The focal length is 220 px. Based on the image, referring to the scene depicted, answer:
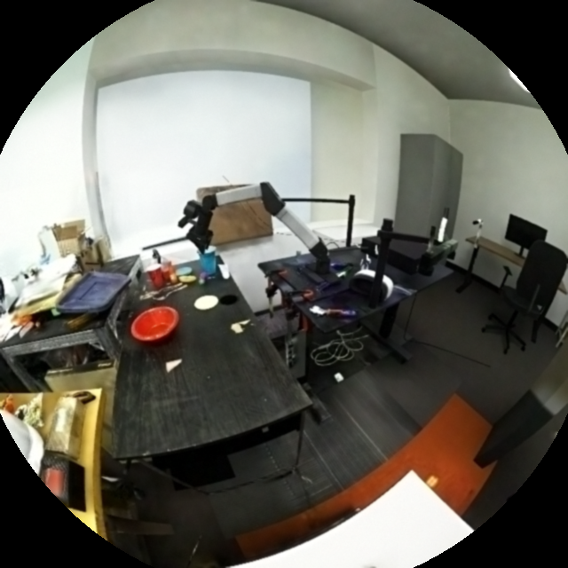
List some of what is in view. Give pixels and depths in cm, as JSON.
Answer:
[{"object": "blue-grey plastic lid", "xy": [77, 299], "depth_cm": 55.5}, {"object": "open carton", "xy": [68, 239], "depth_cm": 71.6}]

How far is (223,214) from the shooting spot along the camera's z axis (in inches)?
55.24

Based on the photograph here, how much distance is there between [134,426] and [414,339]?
6.356ft

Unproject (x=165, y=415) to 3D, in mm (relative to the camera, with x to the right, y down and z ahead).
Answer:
(-278, 309, 385)

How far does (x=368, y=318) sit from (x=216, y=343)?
5.312 ft

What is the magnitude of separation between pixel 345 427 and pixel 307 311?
814 millimetres

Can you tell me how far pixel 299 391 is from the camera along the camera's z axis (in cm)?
47.0

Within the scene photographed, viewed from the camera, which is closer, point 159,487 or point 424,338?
point 159,487

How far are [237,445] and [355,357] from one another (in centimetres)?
118.7

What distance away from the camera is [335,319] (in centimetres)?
69.0

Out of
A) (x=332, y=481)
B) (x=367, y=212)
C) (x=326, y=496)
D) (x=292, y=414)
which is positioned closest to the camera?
(x=292, y=414)

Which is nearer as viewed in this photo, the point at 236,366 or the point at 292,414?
the point at 292,414

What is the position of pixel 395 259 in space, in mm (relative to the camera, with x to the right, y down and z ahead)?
(592, -130, 1034)

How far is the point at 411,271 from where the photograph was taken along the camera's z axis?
95.6 centimetres

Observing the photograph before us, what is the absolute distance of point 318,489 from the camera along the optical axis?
69.0 centimetres

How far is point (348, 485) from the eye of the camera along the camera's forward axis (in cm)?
68.8

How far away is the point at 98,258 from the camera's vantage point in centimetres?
95.1

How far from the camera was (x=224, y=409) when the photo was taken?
422 millimetres
